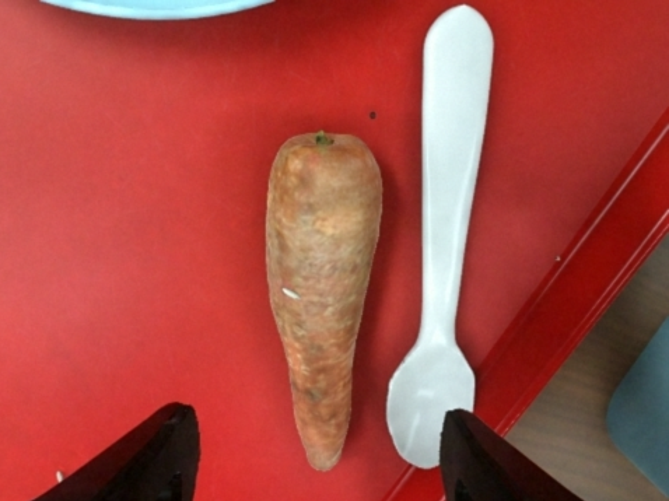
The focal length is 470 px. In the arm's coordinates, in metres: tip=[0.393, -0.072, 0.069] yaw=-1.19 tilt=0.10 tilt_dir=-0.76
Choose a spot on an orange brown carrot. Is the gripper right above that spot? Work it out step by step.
Orange brown carrot: pixel (322, 298)
Going straight down, the gripper lands at: (304, 320)
Offset right in the image ≈ 0.005 m
Offset up in the image ≈ 0.008 m
Image right, in the arm's axes = (cos(yaw), sin(yaw)) = (cos(-1.19), sin(-1.19)) = (0.372, -0.928)
Image up, in the arm's axes = (-sin(yaw), cos(yaw)) = (0.928, 0.372)
Move = offset right × image right + offset up × image up = 0.005 × (0.372, -0.928) + 0.008 × (0.928, 0.372) = (0.009, -0.002) m
Target = tip + move = (0.393, -0.072) + (0.009, -0.002) = (0.402, -0.074) m
Distance to move = √(0.009² + (-0.002)²) = 0.009 m
Lined up (within 0.02 m)? 0.009 < 0.02, so yes
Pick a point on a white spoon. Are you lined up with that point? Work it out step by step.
White spoon: pixel (455, 158)
Going straight down, the gripper lands at: (304, 320)
Offset right in the image ≈ 0.047 m
Offset up in the image ≈ 0.043 m
Image right, in the arm's axes = (cos(yaw), sin(yaw)) = (cos(-1.19), sin(-1.19)) = (0.372, -0.928)
Image up, in the arm's axes = (-sin(yaw), cos(yaw)) = (0.928, 0.372)
Move = offset right × image right + offset up × image up = 0.047 × (0.372, -0.928) + 0.043 × (0.928, 0.372) = (0.057, -0.028) m
Target = tip + move = (0.393, -0.072) + (0.057, -0.028) = (0.450, -0.100) m
Distance to move = √(0.057² + (-0.028)²) = 0.064 m
Lined up (within 0.02 m)? 0.064 ≥ 0.02, so no
